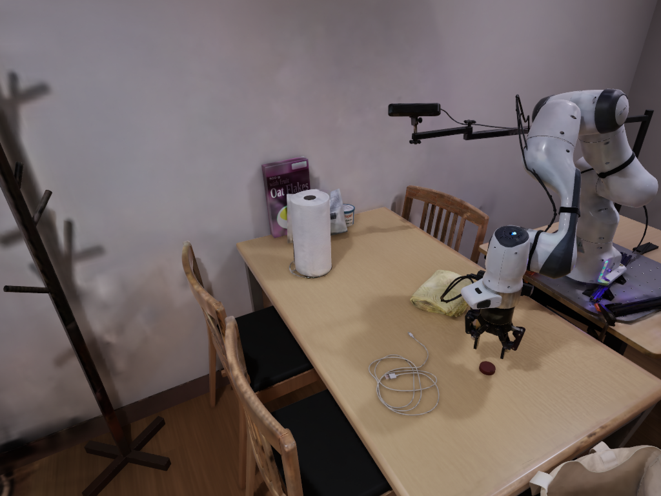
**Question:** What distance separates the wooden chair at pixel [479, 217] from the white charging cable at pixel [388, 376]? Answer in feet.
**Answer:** 3.0 ft

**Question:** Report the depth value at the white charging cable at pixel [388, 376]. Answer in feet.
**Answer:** 3.6 ft

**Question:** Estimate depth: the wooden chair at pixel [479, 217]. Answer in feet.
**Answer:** 5.7 ft

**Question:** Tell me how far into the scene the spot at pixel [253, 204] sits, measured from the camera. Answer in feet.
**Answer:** 5.7 ft

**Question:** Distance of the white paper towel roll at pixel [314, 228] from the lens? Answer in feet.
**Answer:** 4.6 ft

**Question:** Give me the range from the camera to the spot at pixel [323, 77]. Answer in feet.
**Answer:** 5.4 ft

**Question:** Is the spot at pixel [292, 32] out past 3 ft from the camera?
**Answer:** yes

